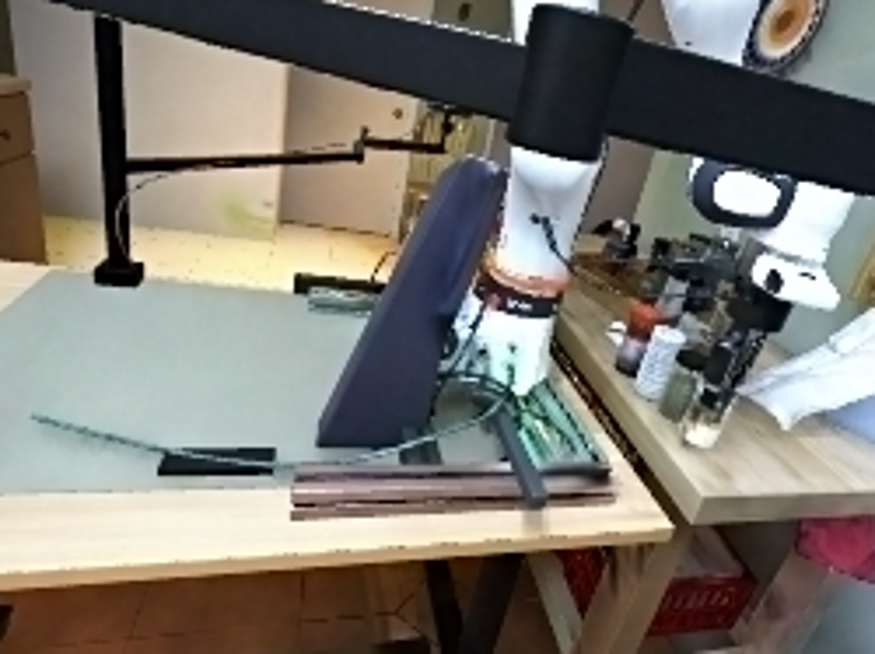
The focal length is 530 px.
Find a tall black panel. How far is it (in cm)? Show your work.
Position in the image: (432, 299)
Opposite edges: (361, 447), (499, 165)
Size in the image = √((499 - 361)² + (447 - 165)²) = 314 px
Real size ≈ 37.5 cm
Depth = focal length × real size / size in the image = 530 × 37.5 / 314 = 63.3 cm
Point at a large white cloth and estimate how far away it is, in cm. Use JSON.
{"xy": [799, 393], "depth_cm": 82.1}
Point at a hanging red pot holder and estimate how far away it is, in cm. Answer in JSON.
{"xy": [841, 536], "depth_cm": 77.0}
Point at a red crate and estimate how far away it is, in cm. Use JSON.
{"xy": [666, 624], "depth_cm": 110.4}
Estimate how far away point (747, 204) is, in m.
0.599
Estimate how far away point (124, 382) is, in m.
0.661
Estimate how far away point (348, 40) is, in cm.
15.0
